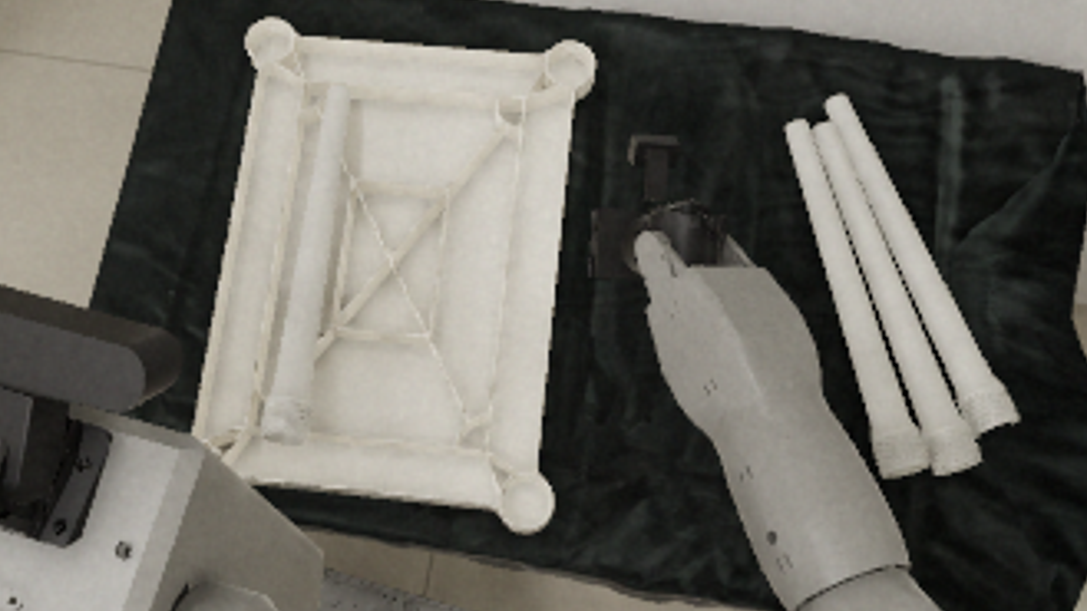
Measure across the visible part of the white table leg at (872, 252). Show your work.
Actual span ≈ 42.6 cm
Endpoints: (820, 122), (960, 471)
Span in pixels = √((960 - 820)² + (471 - 122)²) = 376 px
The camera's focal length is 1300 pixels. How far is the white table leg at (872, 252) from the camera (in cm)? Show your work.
Depth = focal length · actual span / span in pixels = 1300 · 42.6 / 376 = 147.3 cm
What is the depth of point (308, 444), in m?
1.446
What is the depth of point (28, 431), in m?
0.584
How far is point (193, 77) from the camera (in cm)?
159.4
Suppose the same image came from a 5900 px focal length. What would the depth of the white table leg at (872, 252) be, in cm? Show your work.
Depth = focal length · actual span / span in pixels = 5900 · 42.6 / 376 = 668.5 cm
